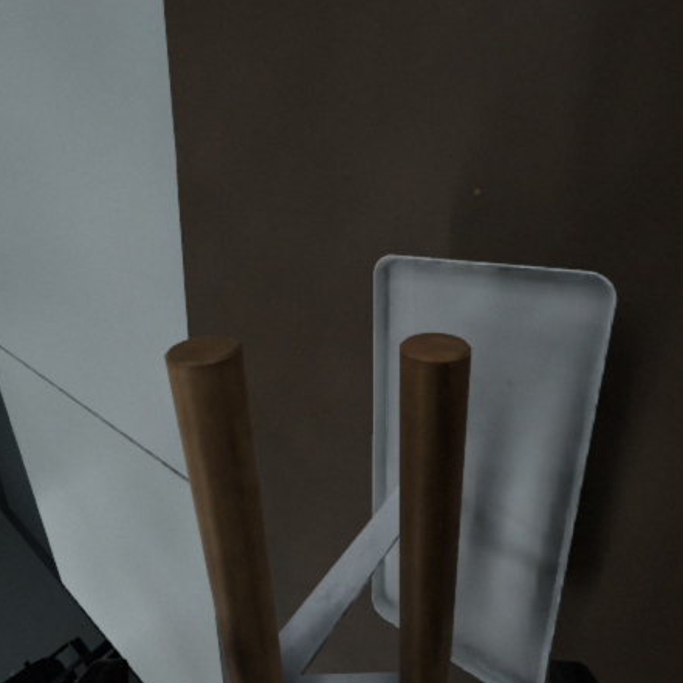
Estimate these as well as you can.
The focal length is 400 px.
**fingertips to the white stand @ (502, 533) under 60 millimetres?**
No.

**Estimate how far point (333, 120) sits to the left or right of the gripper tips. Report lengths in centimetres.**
Maybe 1.7 centimetres left.

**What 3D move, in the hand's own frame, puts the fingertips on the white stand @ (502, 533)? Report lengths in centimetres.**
Go 7.7 centimetres right, 2.9 centimetres down and 11.7 centimetres forward.

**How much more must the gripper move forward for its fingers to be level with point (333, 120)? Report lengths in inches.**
6.4 inches or so.

